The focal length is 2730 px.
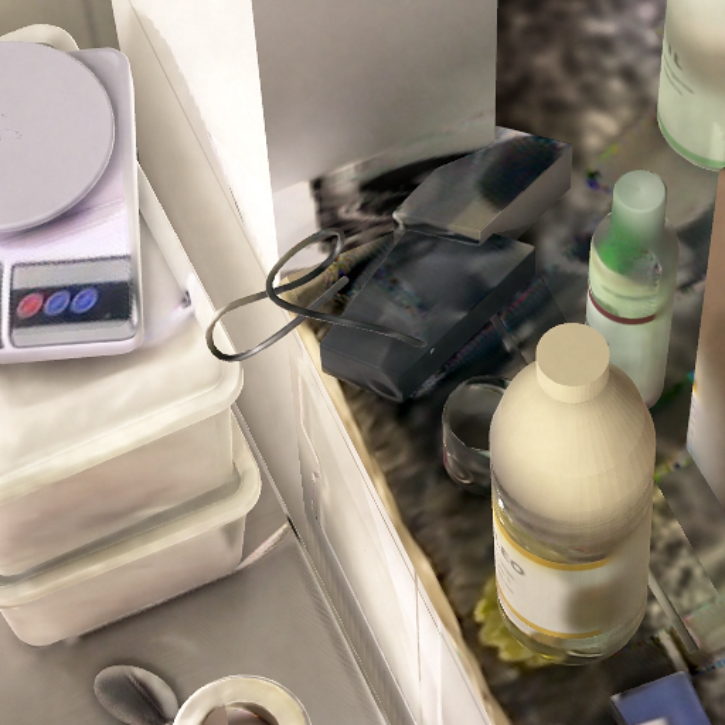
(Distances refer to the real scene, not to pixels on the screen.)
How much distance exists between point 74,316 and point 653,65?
391mm

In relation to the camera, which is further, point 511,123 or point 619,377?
point 511,123

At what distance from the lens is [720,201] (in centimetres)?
131.9

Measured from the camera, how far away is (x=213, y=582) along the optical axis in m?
1.779

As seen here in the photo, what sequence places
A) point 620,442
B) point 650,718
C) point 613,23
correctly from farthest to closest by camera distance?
point 613,23
point 650,718
point 620,442

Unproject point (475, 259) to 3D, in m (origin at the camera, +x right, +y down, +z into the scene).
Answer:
(0.065, -0.059, 1.568)

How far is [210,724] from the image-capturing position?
4.667 ft

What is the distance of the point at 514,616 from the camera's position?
1.448m

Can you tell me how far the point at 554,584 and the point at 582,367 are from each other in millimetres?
162

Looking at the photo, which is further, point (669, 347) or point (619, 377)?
point (669, 347)

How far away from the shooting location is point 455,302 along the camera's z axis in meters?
1.554

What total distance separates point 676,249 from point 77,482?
0.391 metres

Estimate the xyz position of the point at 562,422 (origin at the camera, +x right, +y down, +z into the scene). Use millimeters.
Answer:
(94, 28, 1282)

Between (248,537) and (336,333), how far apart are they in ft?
0.944

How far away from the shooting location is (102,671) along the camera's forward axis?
68.36 inches

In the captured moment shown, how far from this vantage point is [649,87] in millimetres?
1665

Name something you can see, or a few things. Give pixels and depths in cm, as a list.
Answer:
- metal spoon (128, 688): 173.8 cm
- small black box (493, 180): 157.7 cm

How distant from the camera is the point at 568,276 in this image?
1.598 metres
